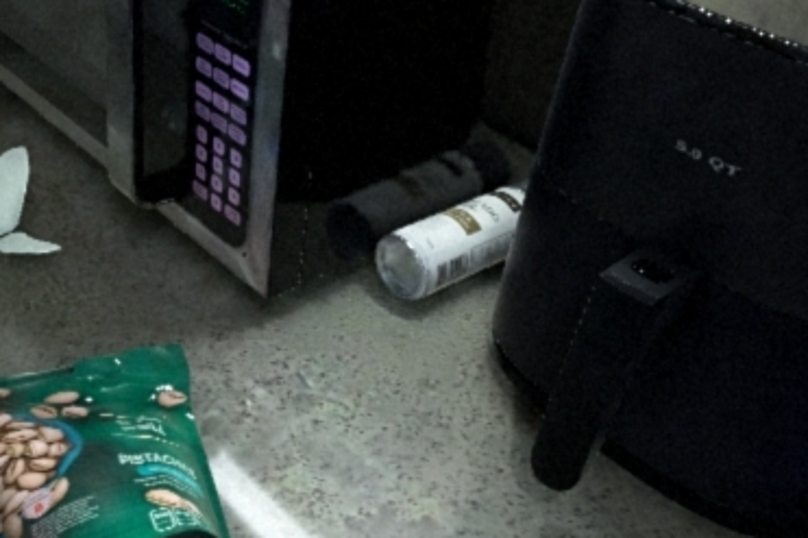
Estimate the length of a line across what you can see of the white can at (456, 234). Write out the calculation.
True span: about 5.2 cm
Edges: (446, 209), (473, 274)
Span in pixels = sqrt((473 - 446)^2 + (274 - 209)^2) = 70 px
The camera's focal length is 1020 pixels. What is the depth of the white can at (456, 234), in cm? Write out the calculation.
Depth = focal length * true span / span in pixels = 1020 * 5.2 / 70 = 75.8 cm
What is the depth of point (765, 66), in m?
0.483
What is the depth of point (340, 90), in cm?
65.0
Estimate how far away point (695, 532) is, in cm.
59.1
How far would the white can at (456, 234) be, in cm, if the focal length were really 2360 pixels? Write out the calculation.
Depth = focal length * true span / span in pixels = 2360 * 5.2 / 70 = 175.3 cm
